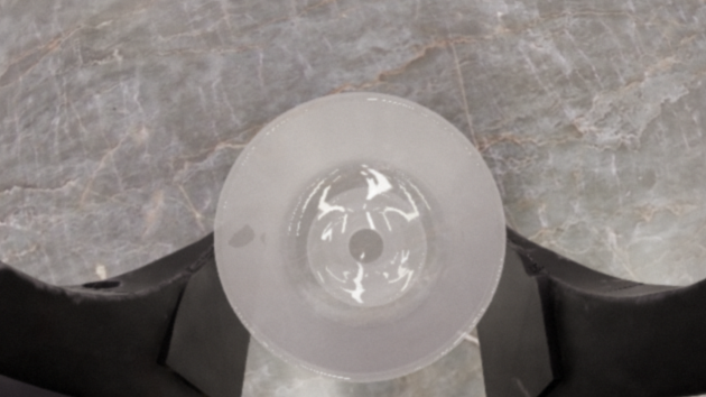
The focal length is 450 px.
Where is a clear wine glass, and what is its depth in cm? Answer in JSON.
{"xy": [372, 208], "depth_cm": 17.3}
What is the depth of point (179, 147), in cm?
23.3
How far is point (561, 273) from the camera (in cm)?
8.4
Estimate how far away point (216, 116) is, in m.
0.236
